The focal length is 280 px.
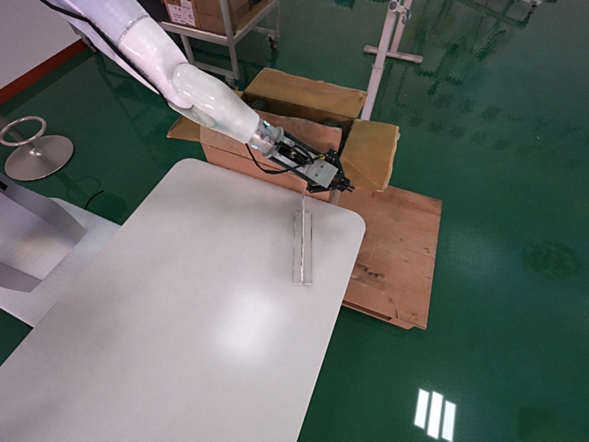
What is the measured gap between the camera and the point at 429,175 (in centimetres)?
165.3

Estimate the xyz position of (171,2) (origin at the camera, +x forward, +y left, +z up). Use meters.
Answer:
(1.694, 0.753, 1.342)

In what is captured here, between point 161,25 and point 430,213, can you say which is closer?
point 430,213

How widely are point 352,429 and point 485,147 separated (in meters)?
1.774

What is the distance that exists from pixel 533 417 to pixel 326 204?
1.153 metres

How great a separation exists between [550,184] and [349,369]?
159.3cm

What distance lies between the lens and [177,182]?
0.807m

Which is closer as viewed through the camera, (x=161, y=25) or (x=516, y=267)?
(x=516, y=267)

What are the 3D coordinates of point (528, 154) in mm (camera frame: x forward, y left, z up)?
(1742, -1478, 419)

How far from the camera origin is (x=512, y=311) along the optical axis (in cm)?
123.8

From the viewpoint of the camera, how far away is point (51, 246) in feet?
3.218

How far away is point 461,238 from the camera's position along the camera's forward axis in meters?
1.429

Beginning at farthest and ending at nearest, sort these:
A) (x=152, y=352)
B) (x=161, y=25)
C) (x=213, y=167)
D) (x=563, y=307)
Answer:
1. (x=161, y=25)
2. (x=563, y=307)
3. (x=213, y=167)
4. (x=152, y=352)

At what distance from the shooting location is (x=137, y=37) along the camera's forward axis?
40.6cm

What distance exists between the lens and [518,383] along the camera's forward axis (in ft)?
3.584

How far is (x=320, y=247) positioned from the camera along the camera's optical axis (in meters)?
0.697

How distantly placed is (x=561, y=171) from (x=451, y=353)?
4.541 feet

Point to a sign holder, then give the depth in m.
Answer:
(304, 242), 0.702 m
